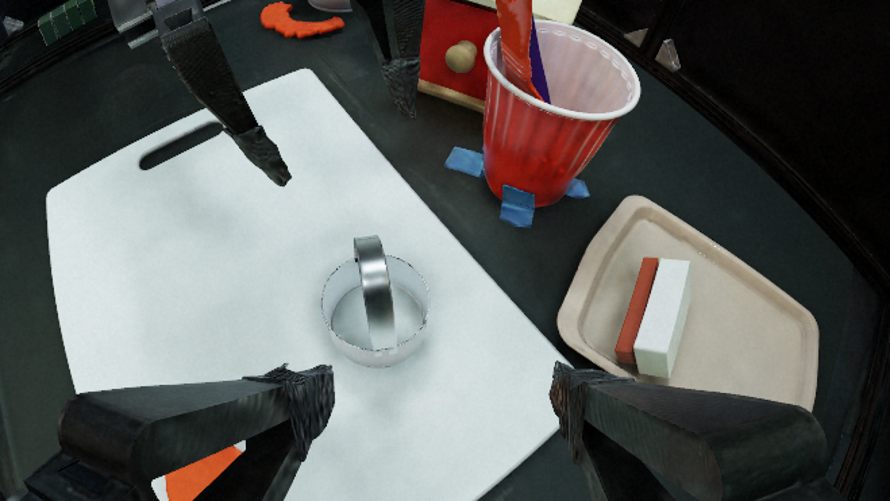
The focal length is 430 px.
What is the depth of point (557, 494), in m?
0.194
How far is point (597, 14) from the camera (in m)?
0.521
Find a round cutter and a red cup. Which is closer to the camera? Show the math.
Round cutter: pixel (372, 281), depth ~ 17.2 cm
Red cup: pixel (584, 76), depth ~ 29.0 cm
Compare the depths: 17.2 < 29.0
Closer: round cutter
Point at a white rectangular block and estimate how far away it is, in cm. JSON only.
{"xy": [654, 338], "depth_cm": 22.0}
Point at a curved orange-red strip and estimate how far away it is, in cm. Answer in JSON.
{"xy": [272, 19], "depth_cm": 40.9}
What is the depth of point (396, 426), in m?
0.202
